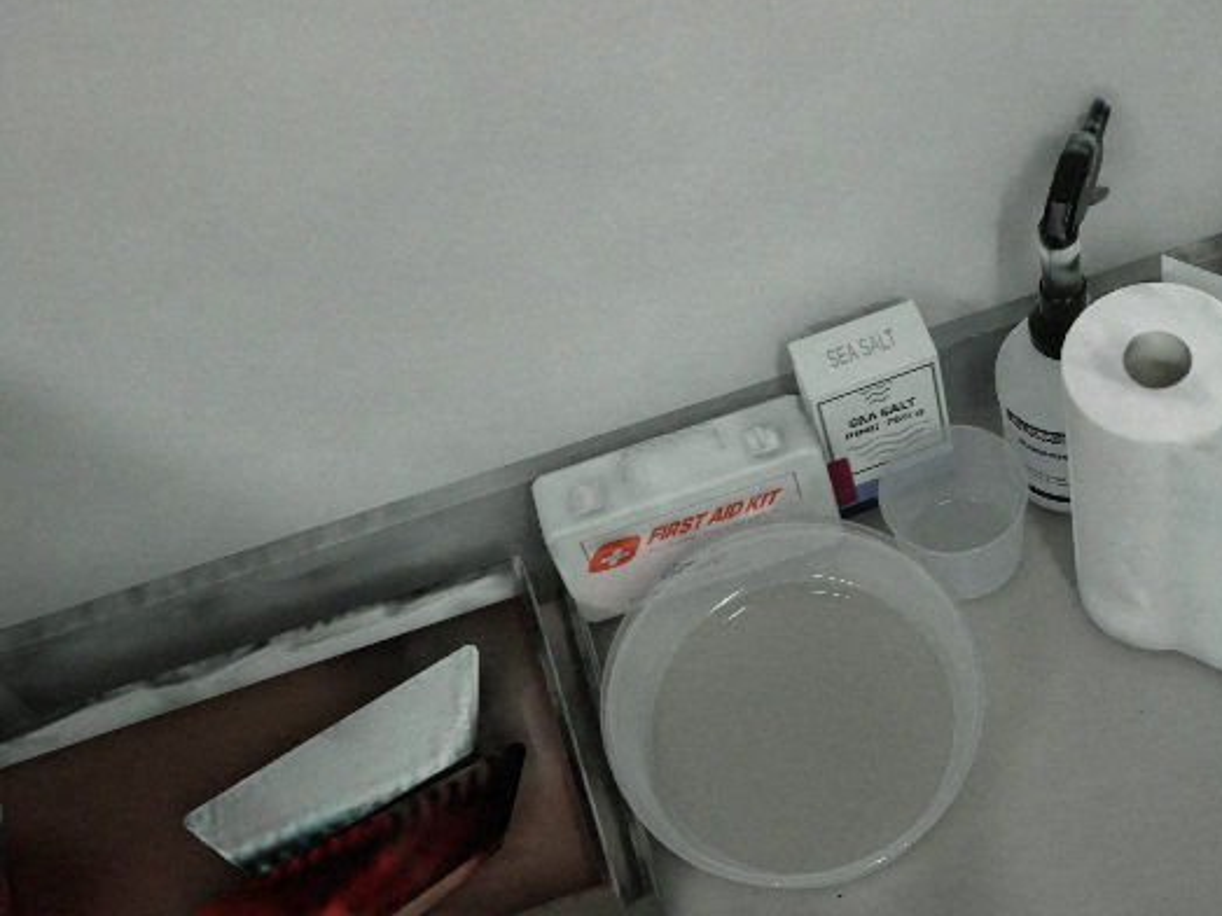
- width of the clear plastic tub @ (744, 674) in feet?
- 0.8 ft
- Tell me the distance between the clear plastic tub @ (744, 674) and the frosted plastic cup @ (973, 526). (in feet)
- 0.7 ft
